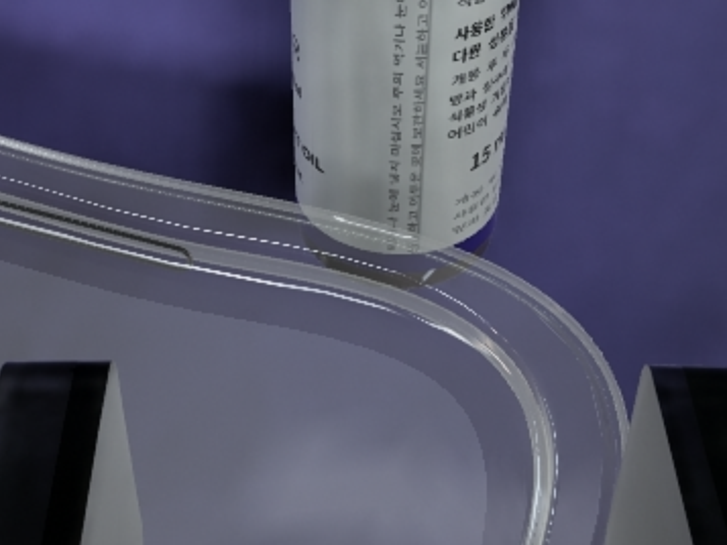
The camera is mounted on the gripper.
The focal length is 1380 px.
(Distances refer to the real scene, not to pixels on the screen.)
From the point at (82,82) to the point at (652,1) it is 69mm.
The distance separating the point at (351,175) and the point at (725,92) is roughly 52mm.
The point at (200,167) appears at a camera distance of 177mm.
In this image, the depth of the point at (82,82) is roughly 168mm.
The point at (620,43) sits 165mm from the camera.
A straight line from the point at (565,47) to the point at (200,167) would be 48mm long.
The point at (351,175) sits 148mm from the camera.
